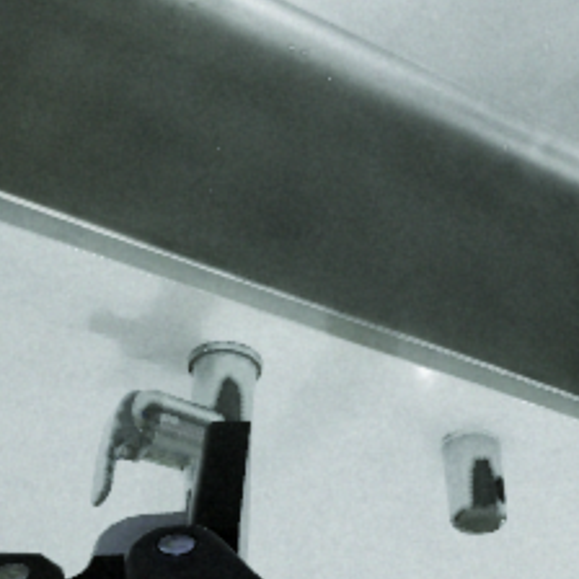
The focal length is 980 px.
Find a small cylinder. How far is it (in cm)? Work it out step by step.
Location: (482, 507)
Edges: (470, 434), (479, 534)
Size in the image = √((479 − 470)² + (534 − 434)²) = 100 px
Real size ≈ 7.2 cm
Distance = focal length × real size / size in the image = 980 × 7.2 / 100 = 70.6 cm
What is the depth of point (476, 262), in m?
0.75
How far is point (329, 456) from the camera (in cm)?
75.8
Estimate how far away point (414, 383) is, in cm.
68.2
